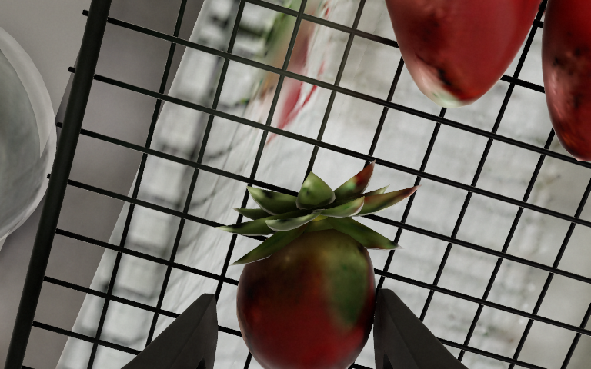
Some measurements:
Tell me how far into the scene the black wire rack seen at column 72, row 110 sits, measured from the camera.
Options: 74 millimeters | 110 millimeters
110 millimeters

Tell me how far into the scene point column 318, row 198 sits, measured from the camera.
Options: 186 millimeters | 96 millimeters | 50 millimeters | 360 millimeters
96 millimeters

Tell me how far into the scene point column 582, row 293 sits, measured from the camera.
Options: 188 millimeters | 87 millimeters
188 millimeters

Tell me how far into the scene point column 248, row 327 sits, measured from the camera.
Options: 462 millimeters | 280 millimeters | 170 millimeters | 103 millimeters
103 millimeters

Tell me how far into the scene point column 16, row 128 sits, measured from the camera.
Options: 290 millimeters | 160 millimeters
160 millimeters

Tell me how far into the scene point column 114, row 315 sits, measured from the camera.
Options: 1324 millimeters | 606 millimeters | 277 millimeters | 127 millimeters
127 millimeters

